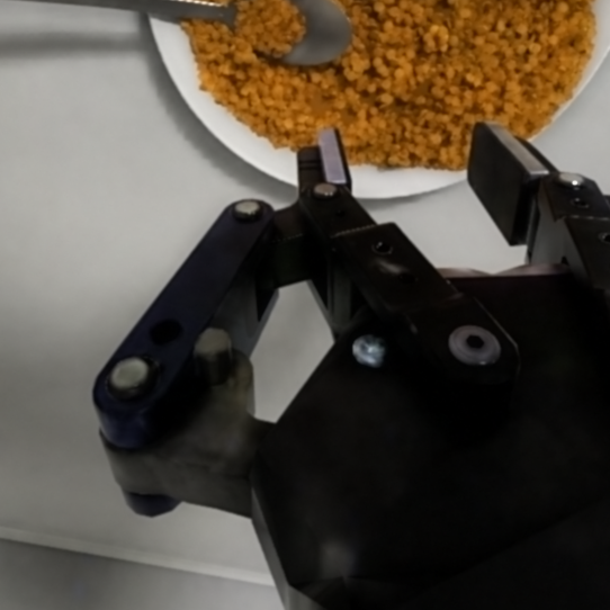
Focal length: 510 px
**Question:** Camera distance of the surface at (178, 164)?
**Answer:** 24.1 cm.

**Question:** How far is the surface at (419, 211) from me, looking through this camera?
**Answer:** 26.6 cm.

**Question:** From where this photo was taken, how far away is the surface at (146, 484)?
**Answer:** 8.5 cm.

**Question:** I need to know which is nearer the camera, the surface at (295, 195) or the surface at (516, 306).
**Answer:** The surface at (516, 306).

